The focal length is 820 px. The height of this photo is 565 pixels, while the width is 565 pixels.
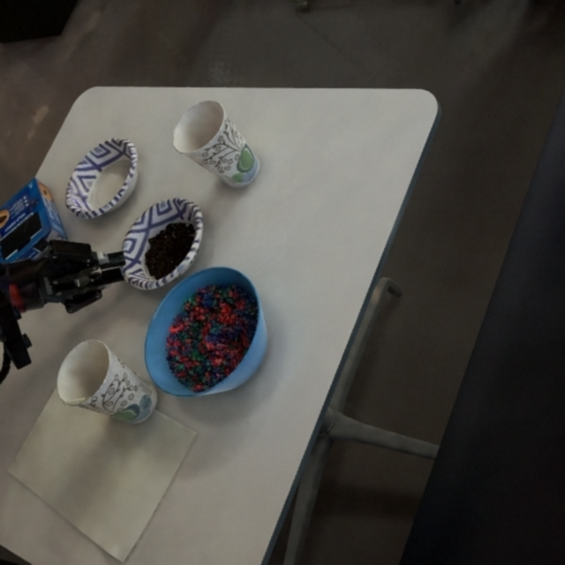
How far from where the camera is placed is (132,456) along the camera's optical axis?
106.9cm

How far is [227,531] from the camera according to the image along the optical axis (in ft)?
3.114

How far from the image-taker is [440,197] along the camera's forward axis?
1.945 m

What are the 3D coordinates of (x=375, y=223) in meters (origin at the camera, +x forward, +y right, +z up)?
(1.034, 0.118, 0.074)

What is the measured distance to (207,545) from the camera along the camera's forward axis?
954mm

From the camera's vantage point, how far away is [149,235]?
1.232 m

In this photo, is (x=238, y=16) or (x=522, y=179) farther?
(x=238, y=16)

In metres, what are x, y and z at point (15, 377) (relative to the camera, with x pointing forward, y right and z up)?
(1.268, -0.415, -0.147)

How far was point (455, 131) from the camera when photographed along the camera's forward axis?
2.009 m

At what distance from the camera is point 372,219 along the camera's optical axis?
3.410ft

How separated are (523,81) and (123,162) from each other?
1.079 meters

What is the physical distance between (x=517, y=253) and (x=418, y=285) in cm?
65.3

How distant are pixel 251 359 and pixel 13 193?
2218 millimetres

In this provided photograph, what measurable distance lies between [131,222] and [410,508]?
2.691 ft

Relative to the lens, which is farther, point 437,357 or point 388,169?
point 437,357

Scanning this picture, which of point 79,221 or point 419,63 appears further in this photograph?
point 419,63

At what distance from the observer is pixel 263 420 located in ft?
3.250

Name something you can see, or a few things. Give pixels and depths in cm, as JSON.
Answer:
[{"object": "square sheet", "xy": [126, 487], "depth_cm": 105.2}, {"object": "blue bowl", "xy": [159, 357], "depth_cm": 105.6}, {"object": "paper cup", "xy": [201, 142], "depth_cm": 117.9}, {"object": "empty patterned paper bowl", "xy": [95, 174], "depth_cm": 137.8}]
